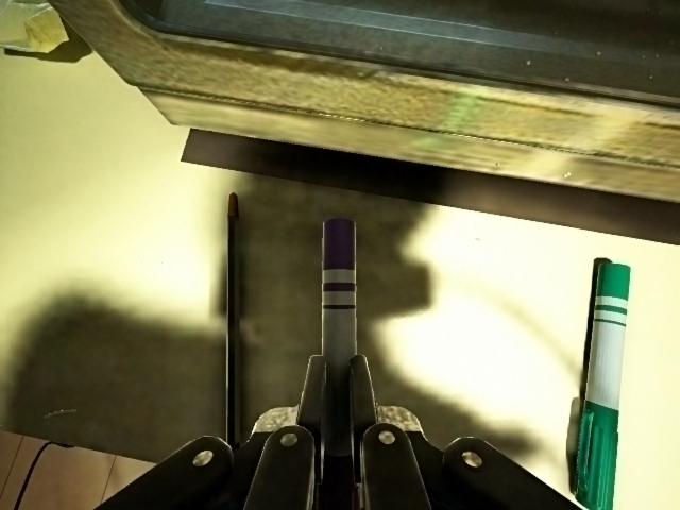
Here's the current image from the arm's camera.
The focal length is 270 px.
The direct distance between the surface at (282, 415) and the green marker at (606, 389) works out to 18.7 cm.
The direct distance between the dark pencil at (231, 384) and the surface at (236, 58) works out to 16.5 cm.
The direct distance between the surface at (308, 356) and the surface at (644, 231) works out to 24.1 cm.
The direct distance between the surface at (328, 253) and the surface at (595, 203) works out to 20.0 cm.
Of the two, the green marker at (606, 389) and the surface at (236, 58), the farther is the green marker at (606, 389).
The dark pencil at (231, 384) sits 15.9 cm from the camera.
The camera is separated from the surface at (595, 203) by 18.7 cm.
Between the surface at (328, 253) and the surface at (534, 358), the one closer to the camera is the surface at (328, 253).
